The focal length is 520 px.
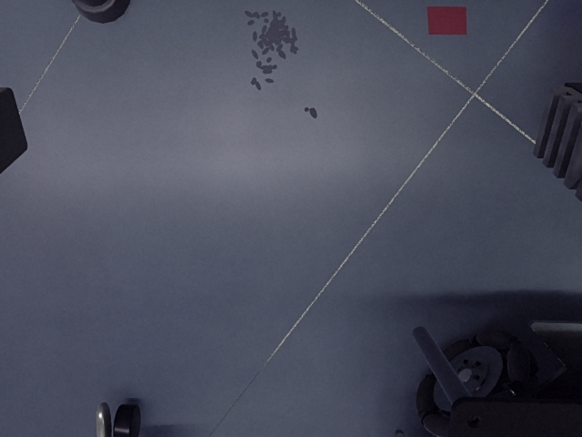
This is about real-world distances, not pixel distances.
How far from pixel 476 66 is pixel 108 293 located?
613 millimetres

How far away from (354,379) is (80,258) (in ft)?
1.465

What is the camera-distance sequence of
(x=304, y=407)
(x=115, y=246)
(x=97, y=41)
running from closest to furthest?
(x=97, y=41)
(x=115, y=246)
(x=304, y=407)

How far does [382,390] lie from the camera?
79.6 centimetres

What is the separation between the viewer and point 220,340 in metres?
0.776

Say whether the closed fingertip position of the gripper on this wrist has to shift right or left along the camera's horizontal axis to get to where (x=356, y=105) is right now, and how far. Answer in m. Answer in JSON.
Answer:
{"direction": "right", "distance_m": 0.092}

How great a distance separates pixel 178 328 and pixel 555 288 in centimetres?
56.4

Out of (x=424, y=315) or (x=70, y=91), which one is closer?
(x=70, y=91)

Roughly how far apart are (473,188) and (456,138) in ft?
0.249

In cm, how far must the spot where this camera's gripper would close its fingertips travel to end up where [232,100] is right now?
63.7

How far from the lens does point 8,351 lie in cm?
77.6

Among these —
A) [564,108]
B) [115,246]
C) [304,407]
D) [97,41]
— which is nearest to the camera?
[564,108]

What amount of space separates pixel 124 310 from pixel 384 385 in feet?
1.345

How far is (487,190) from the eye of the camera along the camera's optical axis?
73.7 cm

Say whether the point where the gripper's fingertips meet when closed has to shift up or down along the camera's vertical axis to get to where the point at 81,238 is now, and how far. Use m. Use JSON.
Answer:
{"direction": "down", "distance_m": 0.046}

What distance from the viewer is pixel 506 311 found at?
2.538 ft

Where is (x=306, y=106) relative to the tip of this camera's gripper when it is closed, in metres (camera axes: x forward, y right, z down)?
(0.618, 0.023, -0.136)

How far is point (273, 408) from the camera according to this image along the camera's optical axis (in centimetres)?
80.0

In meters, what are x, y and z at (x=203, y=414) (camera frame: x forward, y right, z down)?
(0.801, -0.136, 0.304)

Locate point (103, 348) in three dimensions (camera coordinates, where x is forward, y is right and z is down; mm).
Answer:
(776, -282, 195)

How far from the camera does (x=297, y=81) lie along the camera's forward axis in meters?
0.703

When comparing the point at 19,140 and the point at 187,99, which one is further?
the point at 187,99

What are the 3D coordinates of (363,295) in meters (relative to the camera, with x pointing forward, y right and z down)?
(0.765, 0.107, 0.114)

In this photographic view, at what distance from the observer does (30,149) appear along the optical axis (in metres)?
0.716

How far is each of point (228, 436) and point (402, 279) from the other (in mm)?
367

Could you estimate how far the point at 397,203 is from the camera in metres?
0.738

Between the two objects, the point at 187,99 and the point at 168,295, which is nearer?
the point at 187,99
